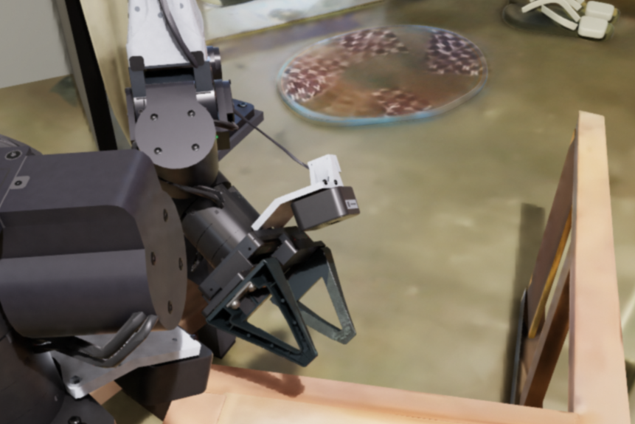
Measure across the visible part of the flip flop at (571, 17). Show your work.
True size: about 25.7 cm
Endpoints: (504, 7), (612, 24)
Size in the image = sqrt((612 - 504)^2 + (24 - 7)^2) = 109 px
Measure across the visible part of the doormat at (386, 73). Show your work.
True size: about 47.5 cm
Endpoints: (275, 87), (486, 62)
Size in the image = sqrt((486 - 275)^2 + (87 - 62)^2) = 212 px
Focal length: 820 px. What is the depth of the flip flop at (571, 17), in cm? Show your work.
Distance = focal length * true size / size in the image = 820 * 25.7 / 109 = 193.3 cm
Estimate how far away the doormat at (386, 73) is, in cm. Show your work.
Distance = focal length * true size / size in the image = 820 * 47.5 / 212 = 183.7 cm
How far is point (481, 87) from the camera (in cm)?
174.2
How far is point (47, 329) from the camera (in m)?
0.321
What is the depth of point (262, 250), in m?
0.631
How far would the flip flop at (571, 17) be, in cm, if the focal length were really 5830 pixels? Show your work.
Distance = focal length * true size / size in the image = 5830 * 25.7 / 109 = 1374.6 cm
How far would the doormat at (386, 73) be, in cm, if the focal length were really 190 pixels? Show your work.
Distance = focal length * true size / size in the image = 190 * 47.5 / 212 = 42.6 cm
